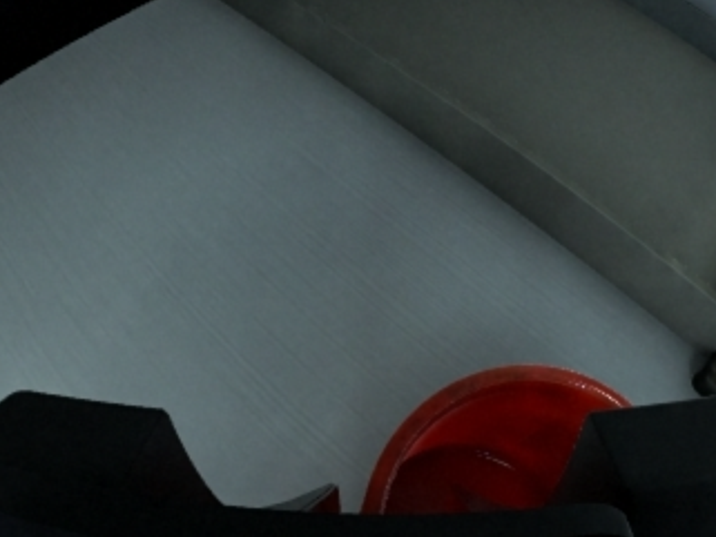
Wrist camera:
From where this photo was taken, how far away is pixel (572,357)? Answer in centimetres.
24.3
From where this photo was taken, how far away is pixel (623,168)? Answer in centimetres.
29.7
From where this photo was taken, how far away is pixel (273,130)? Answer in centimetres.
29.0
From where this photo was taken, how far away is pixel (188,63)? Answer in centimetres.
31.0
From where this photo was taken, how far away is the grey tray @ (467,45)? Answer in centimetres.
33.6
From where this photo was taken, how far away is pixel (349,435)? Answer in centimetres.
21.8
